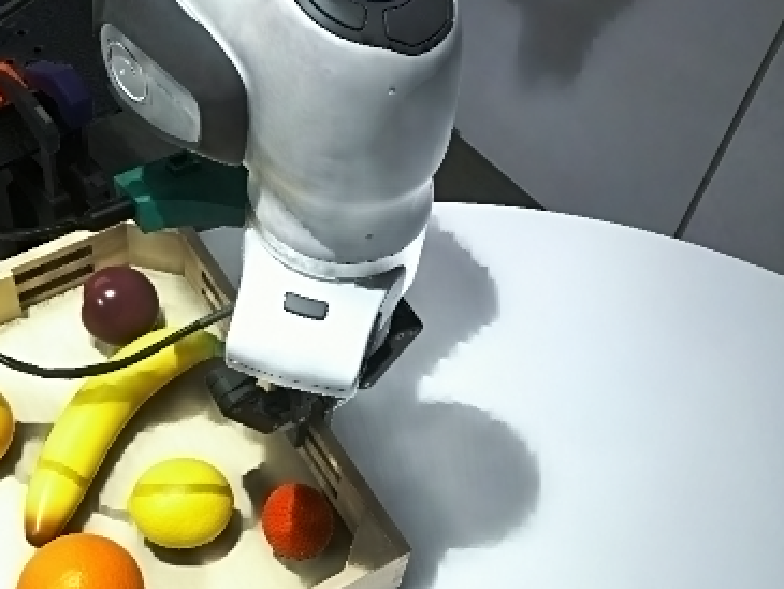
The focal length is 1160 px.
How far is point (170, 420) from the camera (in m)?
0.757
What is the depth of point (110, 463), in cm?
73.7
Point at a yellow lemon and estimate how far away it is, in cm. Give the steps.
Position in the image: (166, 516)
Opposite edges: (126, 503), (233, 503)
Apparent span = 233 − 126 = 107 px
Real span ≈ 6.3 cm
Depth = focal length × real span / apparent span = 1160 × 6.3 / 107 = 68.3 cm
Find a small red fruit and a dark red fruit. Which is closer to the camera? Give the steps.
Small red fruit: pixel (288, 532), depth ≈ 67.0 cm
Dark red fruit: pixel (132, 299), depth ≈ 75.8 cm
Comparison: 67.0 < 75.8
Closer: small red fruit
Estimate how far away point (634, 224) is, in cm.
170.0
